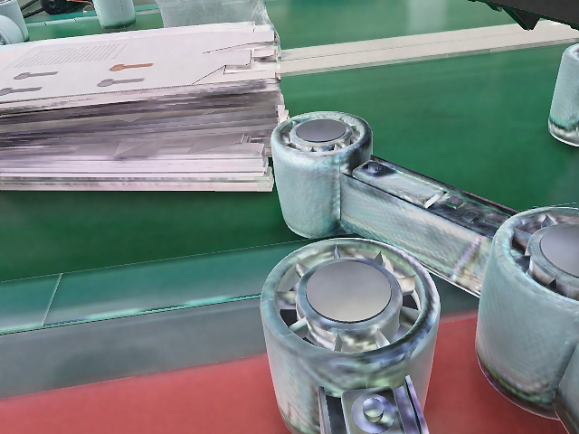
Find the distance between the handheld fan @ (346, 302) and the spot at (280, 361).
2.9 cm.
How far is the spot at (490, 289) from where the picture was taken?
18.0 cm.
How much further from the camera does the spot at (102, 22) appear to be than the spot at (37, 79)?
41.3 cm.
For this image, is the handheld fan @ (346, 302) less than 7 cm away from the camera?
No.
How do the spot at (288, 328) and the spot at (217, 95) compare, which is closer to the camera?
The spot at (288, 328).
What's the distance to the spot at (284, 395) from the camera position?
17.1 cm.
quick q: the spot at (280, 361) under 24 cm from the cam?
Yes.
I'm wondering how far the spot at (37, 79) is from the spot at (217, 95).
12.8 cm.
